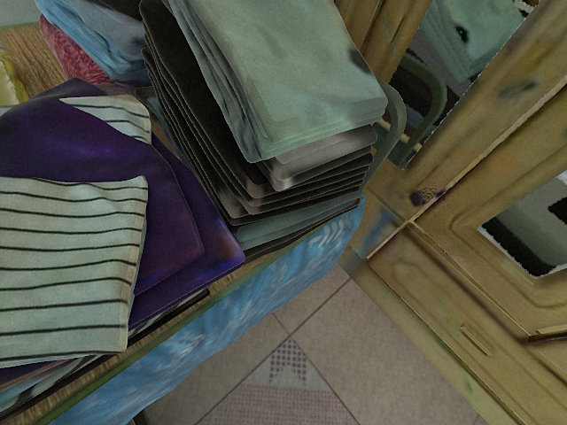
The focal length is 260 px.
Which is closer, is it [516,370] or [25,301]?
[25,301]

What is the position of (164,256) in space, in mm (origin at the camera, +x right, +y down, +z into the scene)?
(-127, 47, 274)

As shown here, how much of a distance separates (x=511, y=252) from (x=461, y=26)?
0.393 metres

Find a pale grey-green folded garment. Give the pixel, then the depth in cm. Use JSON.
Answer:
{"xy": [291, 75], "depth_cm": 25.6}

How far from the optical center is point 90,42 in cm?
45.6

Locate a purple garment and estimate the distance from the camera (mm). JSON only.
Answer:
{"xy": [175, 257], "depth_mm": 273}

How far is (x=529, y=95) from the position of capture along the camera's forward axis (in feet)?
1.193

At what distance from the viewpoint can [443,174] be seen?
50.3 centimetres

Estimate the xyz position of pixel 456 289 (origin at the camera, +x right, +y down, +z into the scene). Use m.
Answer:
(0.403, 0.178, 0.597)

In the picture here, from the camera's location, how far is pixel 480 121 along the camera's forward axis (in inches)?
16.53

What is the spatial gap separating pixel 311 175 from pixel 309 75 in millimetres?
108

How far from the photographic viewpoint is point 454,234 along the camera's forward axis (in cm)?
54.6

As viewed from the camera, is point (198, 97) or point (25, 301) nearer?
point (25, 301)

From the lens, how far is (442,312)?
662 mm

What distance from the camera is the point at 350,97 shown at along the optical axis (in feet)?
0.995

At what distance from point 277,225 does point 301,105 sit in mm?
166

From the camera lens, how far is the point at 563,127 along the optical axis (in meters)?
0.358

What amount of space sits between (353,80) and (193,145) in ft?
0.720
